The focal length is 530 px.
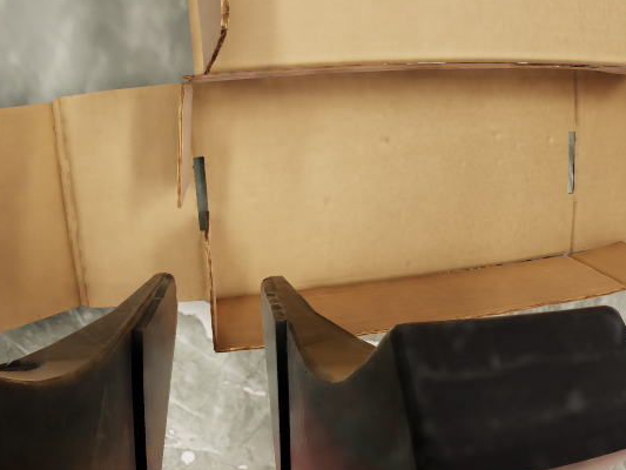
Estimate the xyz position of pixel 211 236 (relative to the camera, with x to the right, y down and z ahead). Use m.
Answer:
(-0.041, 0.001, 0.210)

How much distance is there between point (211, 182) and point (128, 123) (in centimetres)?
4.1

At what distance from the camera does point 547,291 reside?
204 millimetres

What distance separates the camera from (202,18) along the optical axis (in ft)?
0.42

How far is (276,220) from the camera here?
0.701ft

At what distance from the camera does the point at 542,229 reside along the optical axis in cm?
24.1

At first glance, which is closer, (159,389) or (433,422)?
(433,422)

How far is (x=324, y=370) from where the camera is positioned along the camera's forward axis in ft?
0.23

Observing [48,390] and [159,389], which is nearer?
[48,390]

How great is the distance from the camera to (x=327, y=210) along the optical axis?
21.7cm

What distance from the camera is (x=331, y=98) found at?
20.5 cm

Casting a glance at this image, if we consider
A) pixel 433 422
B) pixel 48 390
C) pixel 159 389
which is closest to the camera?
pixel 433 422

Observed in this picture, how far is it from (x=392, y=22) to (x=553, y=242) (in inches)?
5.87

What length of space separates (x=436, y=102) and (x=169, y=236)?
12.5 centimetres

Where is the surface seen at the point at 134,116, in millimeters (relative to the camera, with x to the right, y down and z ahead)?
(-69, -46, 192)

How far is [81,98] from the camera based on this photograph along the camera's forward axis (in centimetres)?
18.6

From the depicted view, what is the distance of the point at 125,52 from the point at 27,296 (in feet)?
0.35

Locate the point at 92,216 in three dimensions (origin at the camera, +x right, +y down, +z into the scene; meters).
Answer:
(-0.089, -0.007, 0.199)

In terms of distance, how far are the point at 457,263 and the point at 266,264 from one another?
0.09 metres

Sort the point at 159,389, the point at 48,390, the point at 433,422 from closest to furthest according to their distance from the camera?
the point at 433,422, the point at 48,390, the point at 159,389

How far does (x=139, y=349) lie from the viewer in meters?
0.10

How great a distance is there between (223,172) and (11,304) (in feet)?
0.33
